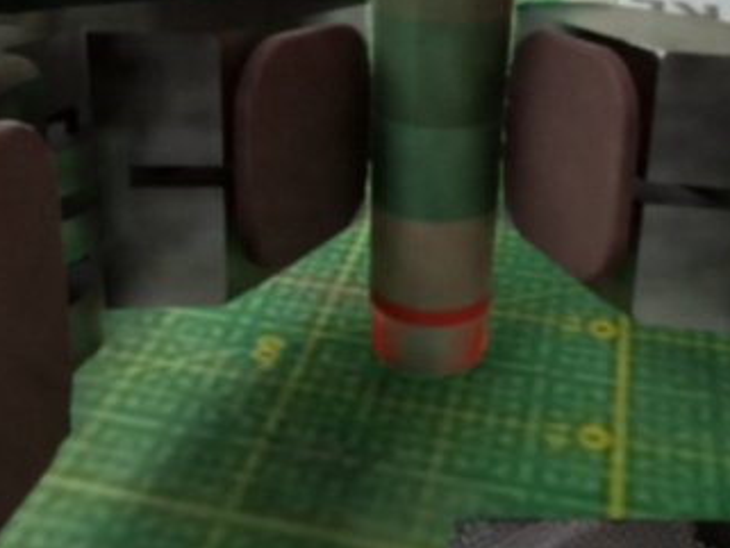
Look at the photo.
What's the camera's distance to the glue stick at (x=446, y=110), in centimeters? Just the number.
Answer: 12.3
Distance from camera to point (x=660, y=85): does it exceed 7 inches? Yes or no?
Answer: no
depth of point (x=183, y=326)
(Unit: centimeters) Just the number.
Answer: 16.0
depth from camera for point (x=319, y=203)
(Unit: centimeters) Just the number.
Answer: 12.5
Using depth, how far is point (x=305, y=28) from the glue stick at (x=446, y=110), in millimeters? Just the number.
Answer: 22
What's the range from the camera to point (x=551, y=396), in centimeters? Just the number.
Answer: 14.5
